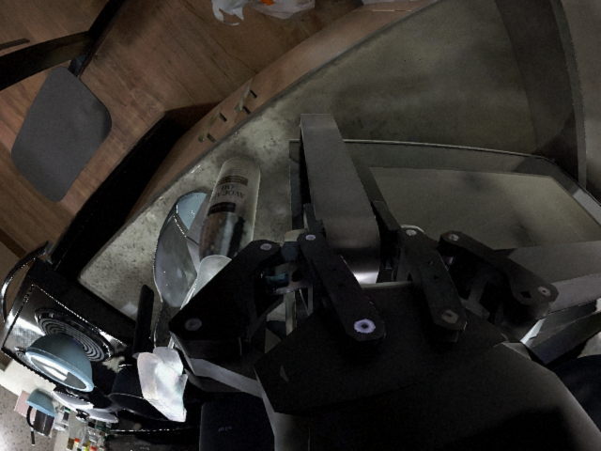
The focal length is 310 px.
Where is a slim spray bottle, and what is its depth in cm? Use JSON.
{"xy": [224, 232], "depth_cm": 26.1}
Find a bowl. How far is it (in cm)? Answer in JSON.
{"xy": [67, 352], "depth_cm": 48.6}
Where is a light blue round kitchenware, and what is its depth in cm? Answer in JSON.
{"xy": [75, 379], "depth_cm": 49.9}
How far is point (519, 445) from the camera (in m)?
0.026
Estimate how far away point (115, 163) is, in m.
1.270
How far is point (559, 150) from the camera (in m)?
0.309
